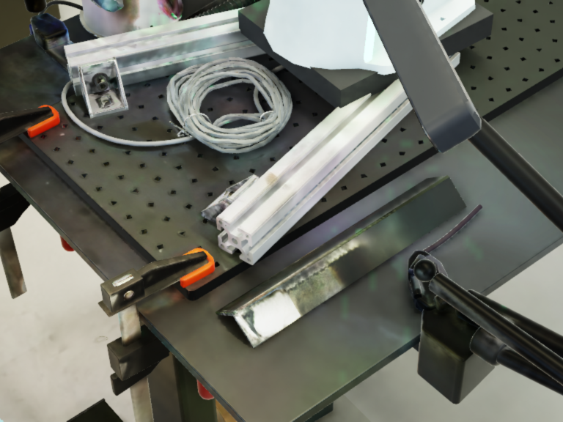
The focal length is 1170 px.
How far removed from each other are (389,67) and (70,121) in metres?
0.328

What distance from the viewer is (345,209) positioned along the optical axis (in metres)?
1.113

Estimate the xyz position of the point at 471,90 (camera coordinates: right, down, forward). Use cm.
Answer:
(19.8, -12.5, 121.8)

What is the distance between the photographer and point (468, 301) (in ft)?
3.062

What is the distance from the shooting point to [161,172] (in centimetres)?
113.8

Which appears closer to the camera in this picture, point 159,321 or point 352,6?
point 159,321

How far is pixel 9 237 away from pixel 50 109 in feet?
0.501

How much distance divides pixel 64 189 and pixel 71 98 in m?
0.126

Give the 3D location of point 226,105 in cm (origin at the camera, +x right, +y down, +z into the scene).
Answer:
(-5.6, -10.8, 120.9)

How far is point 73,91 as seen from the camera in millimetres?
1252

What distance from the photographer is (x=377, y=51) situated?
1151 millimetres

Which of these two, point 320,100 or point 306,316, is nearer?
point 306,316

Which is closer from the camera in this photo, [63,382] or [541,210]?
[541,210]

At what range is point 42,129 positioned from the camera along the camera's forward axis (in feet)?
3.876

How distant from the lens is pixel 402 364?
6.193 feet

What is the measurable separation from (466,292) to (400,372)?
0.958 meters

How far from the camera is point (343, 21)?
3.666 ft
